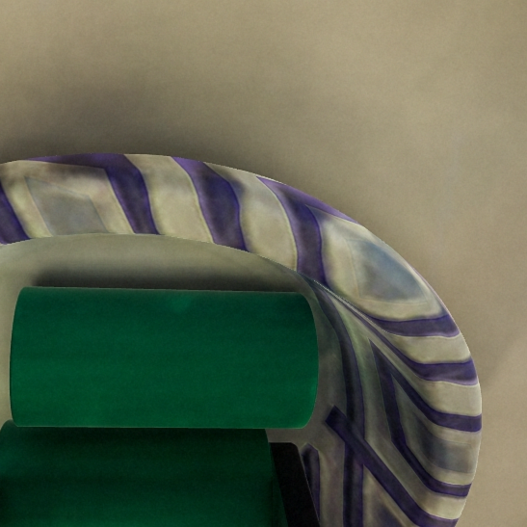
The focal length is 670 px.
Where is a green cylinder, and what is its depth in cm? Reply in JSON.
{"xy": [220, 334], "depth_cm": 13.3}
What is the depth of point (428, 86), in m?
0.128
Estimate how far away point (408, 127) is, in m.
0.133
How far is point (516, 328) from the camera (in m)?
0.163
